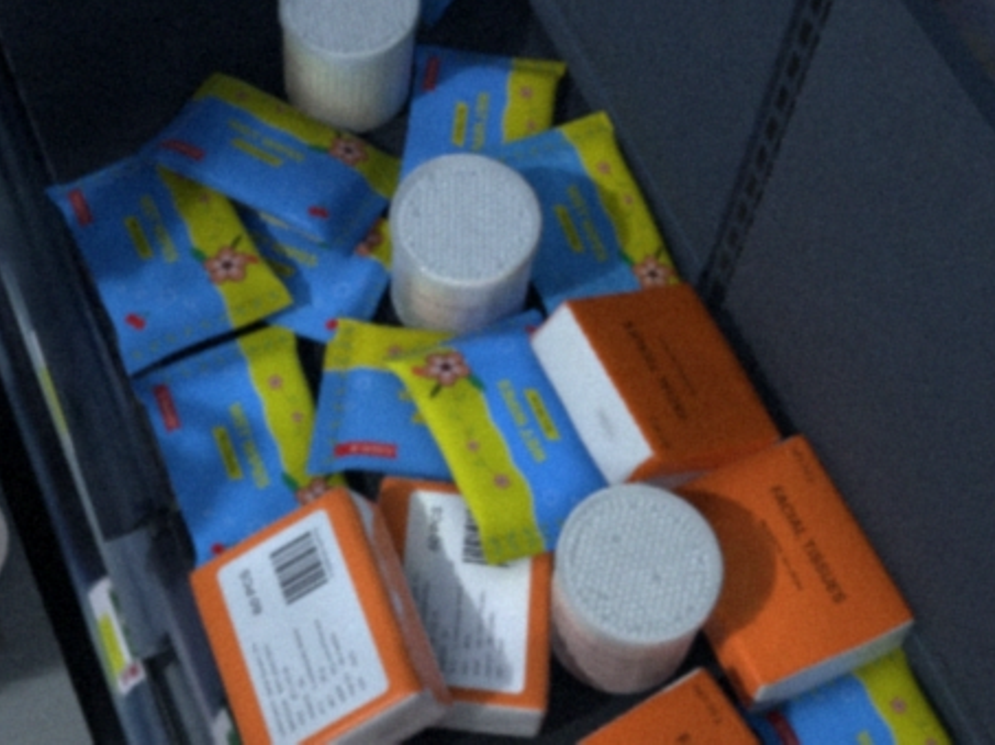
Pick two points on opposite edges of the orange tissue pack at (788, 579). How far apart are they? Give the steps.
True size ≈ 11.1 cm
Edges: (733, 462), (834, 676)
Size in the image = sqrt((834 - 733)^2 + (676 - 462)^2) = 237 px
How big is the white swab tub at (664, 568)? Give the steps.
True size ≈ 7.8 cm
Edges: (578, 505), (700, 627)
Size in the image = sqrt((700 - 578)^2 + (627 - 505)^2) = 173 px
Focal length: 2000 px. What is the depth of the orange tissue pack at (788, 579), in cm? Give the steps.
Depth = focal length * true size / size in the image = 2000 * 11.1 / 237 = 93.7 cm
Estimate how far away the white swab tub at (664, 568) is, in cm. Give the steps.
Depth = focal length * true size / size in the image = 2000 * 7.8 / 173 = 90.2 cm
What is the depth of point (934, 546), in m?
0.912
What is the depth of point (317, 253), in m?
1.079
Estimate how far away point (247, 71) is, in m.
1.161
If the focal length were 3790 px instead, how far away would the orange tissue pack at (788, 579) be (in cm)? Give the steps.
Depth = focal length * true size / size in the image = 3790 * 11.1 / 237 = 177.5 cm
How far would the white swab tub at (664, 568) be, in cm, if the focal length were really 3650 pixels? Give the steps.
Depth = focal length * true size / size in the image = 3650 * 7.8 / 173 = 164.6 cm
